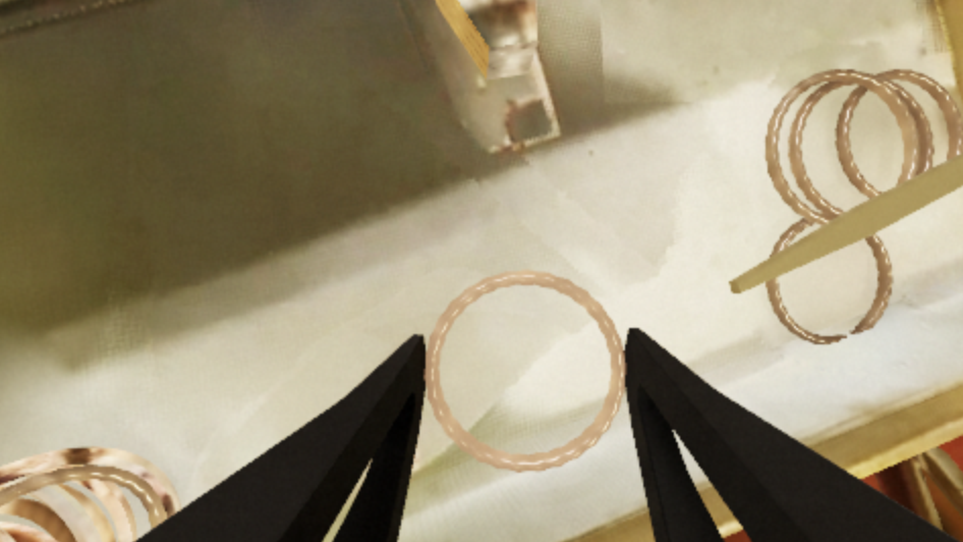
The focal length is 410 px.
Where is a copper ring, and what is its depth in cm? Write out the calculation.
Location: (505, 280)
Edges: (525, 268), (525, 472)
Size in the image = 472 - 268 = 204 px
Actual size: about 5.6 cm
Distance = focal length * actual size / size in the image = 410 * 5.6 / 204 = 11.3 cm
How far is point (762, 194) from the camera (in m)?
0.18
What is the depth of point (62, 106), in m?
0.15
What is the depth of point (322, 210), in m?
0.16
